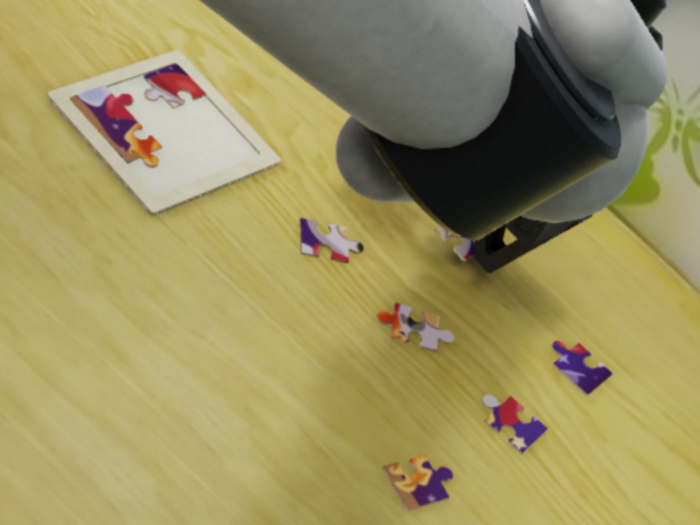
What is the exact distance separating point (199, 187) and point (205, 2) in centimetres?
56.2

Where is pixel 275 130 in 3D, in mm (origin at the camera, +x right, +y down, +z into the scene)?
(-49, -87, 1115)

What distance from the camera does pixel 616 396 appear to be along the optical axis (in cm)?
106.0

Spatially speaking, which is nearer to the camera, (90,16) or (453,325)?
(453,325)

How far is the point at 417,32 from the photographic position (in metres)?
0.503

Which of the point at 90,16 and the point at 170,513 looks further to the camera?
the point at 90,16

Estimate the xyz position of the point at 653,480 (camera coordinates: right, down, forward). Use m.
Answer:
(0.185, 0.132, 1.024)

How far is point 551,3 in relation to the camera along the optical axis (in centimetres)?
56.3

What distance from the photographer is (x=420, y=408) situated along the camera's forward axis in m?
0.998

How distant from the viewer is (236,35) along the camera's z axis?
3.824 ft

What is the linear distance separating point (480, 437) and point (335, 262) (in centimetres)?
14.5

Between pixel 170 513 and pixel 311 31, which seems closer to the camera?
pixel 311 31

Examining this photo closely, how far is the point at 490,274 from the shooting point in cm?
109.4

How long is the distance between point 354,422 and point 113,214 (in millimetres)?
194

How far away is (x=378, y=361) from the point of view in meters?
1.011

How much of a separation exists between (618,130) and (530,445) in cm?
44.1

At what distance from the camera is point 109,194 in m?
1.026
